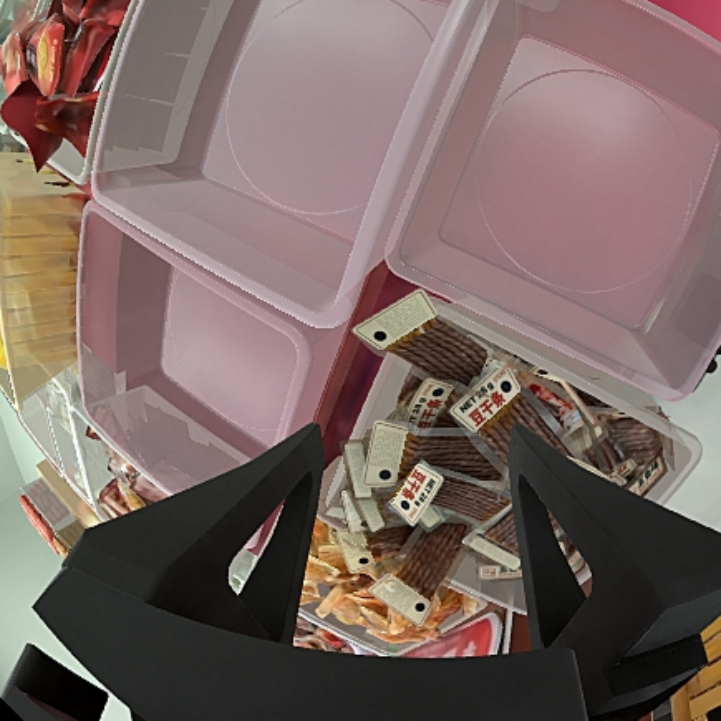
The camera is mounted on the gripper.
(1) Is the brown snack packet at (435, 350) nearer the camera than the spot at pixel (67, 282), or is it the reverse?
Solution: The brown snack packet at (435, 350)
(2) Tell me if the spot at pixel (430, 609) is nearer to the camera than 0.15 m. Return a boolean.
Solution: False
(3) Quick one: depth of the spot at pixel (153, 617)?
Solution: About 3.8 cm
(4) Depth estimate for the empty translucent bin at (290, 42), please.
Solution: About 30.7 cm
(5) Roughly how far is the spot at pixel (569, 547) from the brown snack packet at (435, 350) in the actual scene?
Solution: About 28.0 cm
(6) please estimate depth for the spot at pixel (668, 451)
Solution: About 28.3 cm
